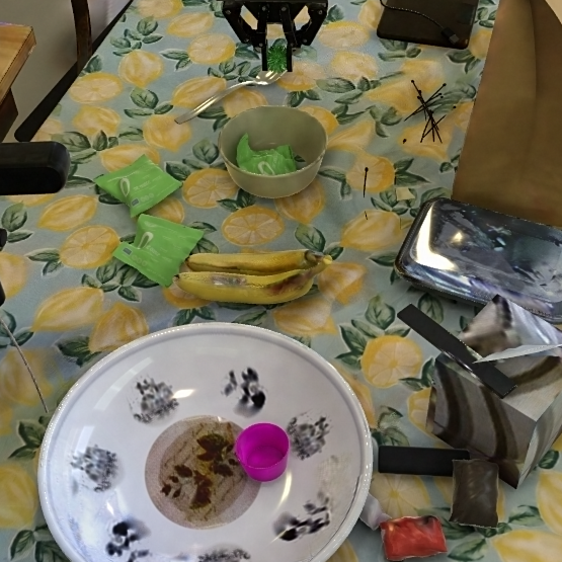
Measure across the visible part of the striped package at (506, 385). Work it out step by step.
Physical span: about 16.2 cm
Opposite edges: (464, 449), (548, 323)
Span in the image = sqrt((548 - 464)^2 + (449 - 323)^2) = 151 px
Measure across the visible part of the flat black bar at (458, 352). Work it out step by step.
Physical span: about 14.5 cm
Opposite edges: (402, 309), (511, 392)
Span in the image = sqrt((511 - 402)^2 + (392 - 309)^2) = 137 px
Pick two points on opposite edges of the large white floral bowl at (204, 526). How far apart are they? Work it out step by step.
Physical span: about 33.6 cm
Opposite edges: (41, 508), (368, 426)
Span in the image = sqrt((368 - 41)^2 + (508 - 426)^2) = 337 px
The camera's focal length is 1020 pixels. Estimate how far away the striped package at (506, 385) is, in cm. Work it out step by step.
Depth = focal length * physical span / span in the image = 1020 * 16.2 / 151 = 109.4 cm
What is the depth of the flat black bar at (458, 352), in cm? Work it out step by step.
Depth = focal length * physical span / span in the image = 1020 * 14.5 / 137 = 108.0 cm
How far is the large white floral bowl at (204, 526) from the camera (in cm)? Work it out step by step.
Depth = focal length * physical span / span in the image = 1020 * 33.6 / 337 = 101.7 cm
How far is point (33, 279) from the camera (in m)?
1.274
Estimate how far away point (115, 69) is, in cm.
156.3
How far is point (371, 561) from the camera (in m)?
1.019
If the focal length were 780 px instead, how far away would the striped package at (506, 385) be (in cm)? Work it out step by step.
Depth = focal length * physical span / span in the image = 780 * 16.2 / 151 = 83.7 cm
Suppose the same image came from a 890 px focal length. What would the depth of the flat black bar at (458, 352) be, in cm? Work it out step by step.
Depth = focal length * physical span / span in the image = 890 * 14.5 / 137 = 94.2 cm
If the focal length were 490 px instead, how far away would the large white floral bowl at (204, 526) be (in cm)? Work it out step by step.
Depth = focal length * physical span / span in the image = 490 * 33.6 / 337 = 48.9 cm
